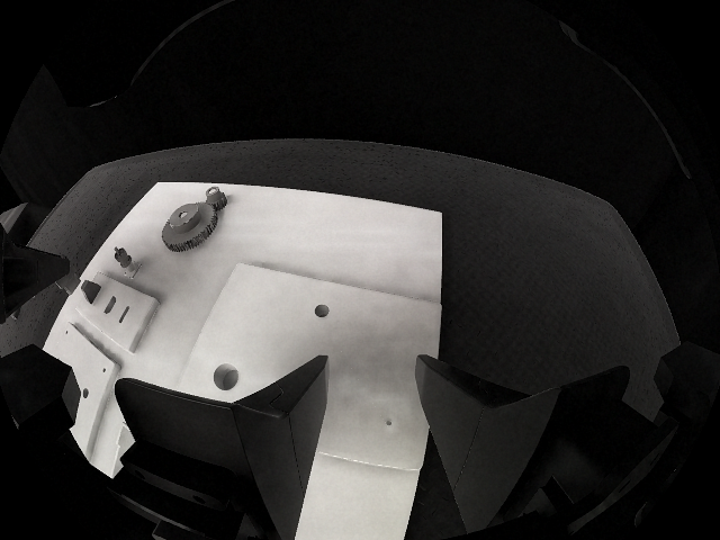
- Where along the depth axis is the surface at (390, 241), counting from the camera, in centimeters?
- Depth: 21.6 centimeters.
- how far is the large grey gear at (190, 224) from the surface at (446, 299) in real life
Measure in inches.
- I'd say 9.2 inches.
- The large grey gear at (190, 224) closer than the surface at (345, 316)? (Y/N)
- N
